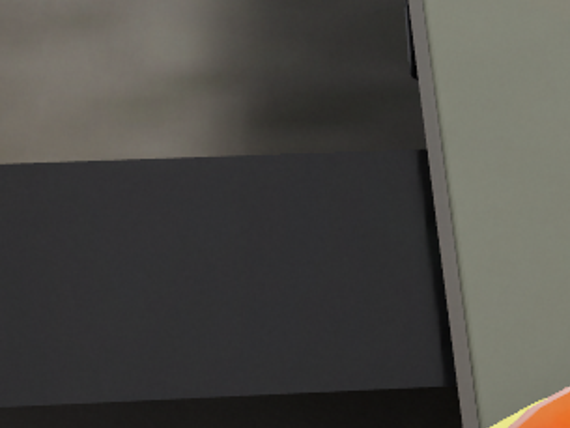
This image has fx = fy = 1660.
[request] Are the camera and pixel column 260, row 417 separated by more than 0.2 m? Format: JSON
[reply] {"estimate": true}
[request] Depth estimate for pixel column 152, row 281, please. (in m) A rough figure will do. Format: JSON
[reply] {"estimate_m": 0.31}
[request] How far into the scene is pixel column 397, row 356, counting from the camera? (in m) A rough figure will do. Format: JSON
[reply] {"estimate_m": 0.30}
